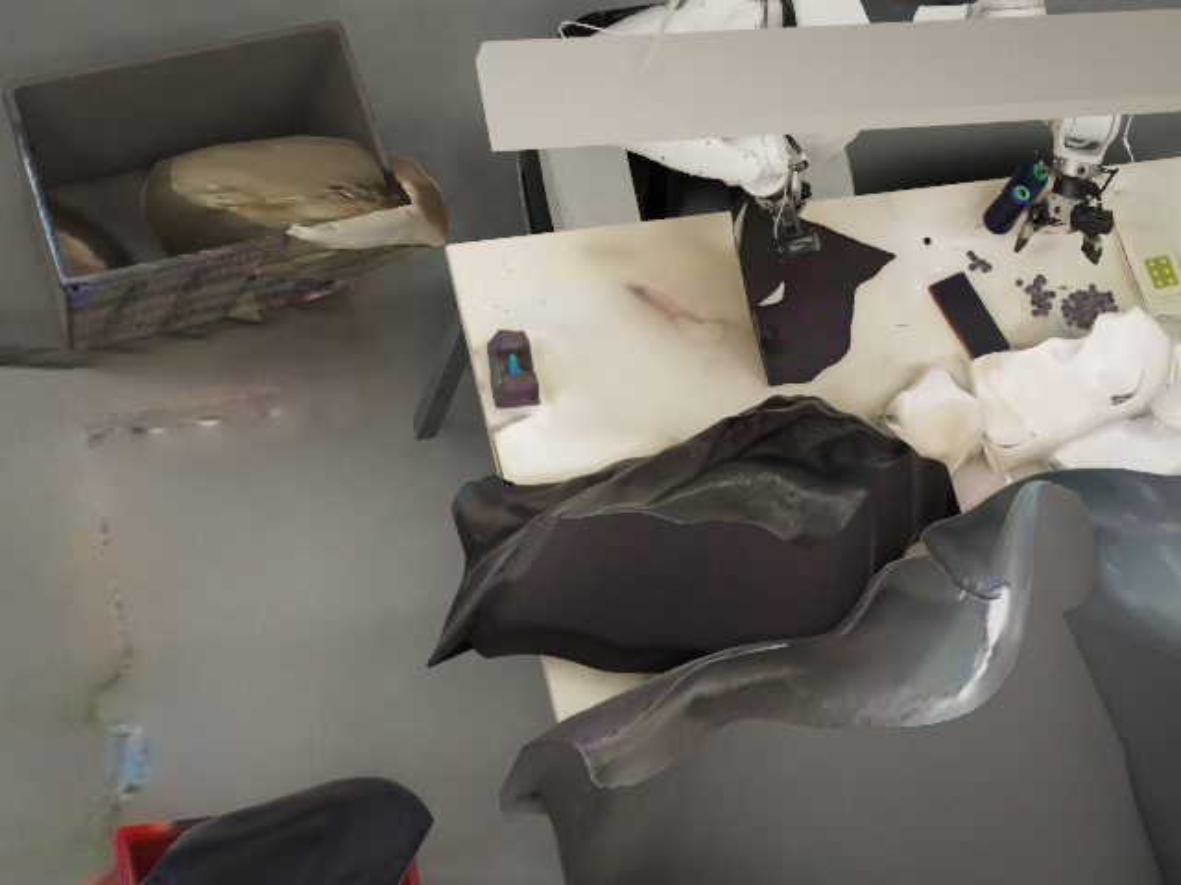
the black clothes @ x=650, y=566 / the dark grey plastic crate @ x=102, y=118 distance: 1.56 metres.
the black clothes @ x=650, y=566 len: 0.64 metres.
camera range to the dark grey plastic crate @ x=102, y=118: 5.17 metres.
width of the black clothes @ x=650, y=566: 0.35 metres.
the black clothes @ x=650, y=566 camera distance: 4.30 metres.
